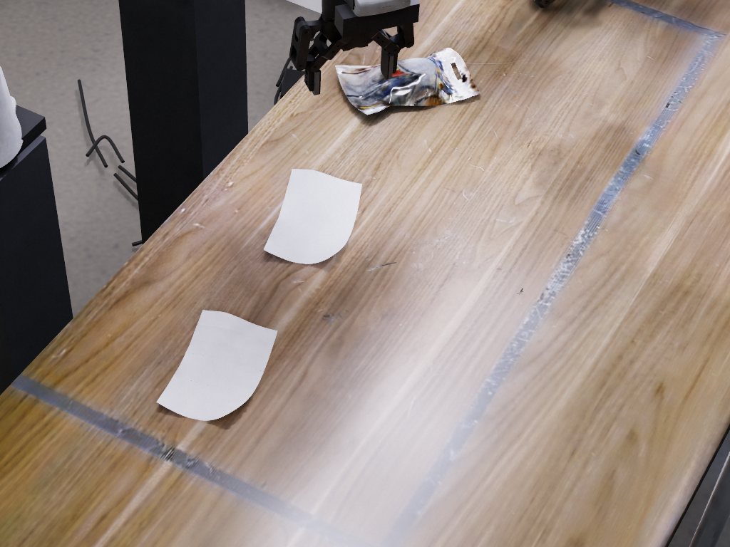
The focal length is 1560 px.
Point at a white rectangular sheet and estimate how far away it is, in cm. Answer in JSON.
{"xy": [300, 228], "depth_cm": 197.9}
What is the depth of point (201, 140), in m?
2.512
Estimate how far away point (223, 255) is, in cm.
194.5
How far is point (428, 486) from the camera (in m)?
1.718
